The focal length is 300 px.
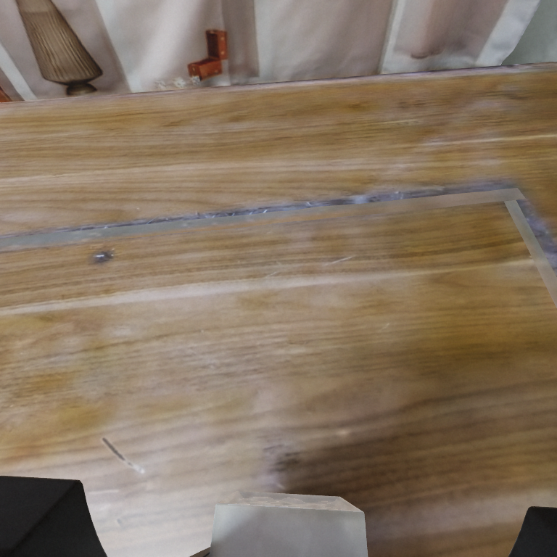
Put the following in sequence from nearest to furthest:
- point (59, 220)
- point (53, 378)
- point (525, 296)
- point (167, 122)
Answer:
point (53, 378)
point (525, 296)
point (59, 220)
point (167, 122)

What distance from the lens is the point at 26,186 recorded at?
339 millimetres

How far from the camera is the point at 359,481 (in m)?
0.191

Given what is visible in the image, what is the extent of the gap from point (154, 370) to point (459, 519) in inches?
8.70

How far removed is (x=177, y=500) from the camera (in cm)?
18.8

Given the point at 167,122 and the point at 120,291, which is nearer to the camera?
the point at 120,291

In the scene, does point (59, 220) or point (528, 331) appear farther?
point (59, 220)

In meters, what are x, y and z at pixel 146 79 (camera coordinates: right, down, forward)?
(-0.189, -0.286, 0.435)

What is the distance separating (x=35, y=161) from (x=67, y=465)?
0.344 m

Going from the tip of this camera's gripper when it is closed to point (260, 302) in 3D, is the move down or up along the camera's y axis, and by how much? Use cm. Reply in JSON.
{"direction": "up", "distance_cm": 9.2}

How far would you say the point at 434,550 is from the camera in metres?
0.174

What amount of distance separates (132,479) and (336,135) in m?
0.394

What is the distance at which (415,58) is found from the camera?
450 mm

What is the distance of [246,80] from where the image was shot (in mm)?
452

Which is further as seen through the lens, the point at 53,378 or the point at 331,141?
the point at 331,141

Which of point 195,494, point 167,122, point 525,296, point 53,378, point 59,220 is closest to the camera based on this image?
point 195,494

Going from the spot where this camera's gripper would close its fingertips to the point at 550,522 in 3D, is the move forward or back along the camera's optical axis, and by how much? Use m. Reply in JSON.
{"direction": "back", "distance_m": 0.084}

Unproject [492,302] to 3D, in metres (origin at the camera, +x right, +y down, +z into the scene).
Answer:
(0.180, 0.020, 0.254)

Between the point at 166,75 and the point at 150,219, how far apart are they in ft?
0.836

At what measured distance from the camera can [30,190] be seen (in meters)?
0.335

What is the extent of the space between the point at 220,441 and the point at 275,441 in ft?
0.122

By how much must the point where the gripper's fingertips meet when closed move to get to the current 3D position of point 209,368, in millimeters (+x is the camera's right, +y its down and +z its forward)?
(-55, -45, 109)

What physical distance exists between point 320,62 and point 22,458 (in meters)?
0.553

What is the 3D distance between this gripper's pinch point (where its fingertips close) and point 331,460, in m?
0.083

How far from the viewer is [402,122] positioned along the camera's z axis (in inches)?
15.32

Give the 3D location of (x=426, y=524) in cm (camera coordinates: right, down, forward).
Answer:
(8.8, 14.6, 18.0)

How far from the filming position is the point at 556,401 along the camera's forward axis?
214mm
